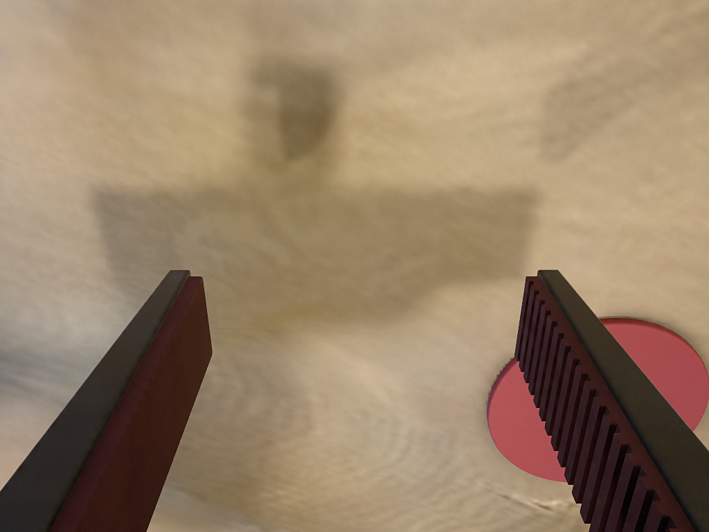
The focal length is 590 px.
I can touch the point at 689,370 with my fingertips by moving 13 cm right, 7 cm down and 6 cm forward.
In the camera picture, the vertical way to aim at the point at 551,471 is down.
Pointing the fingers straight at the point at 628,340 calls for a shift of 10 cm right and 5 cm down.
Along the tool axis, the point at 551,471 sits beyond the tool tip by 7 cm.
Aligning the TCP with the point at 551,471 requires a shift to the right.
Depth-wise, along the approach, the point at 628,340 lies in front of the fingers by 6 cm.
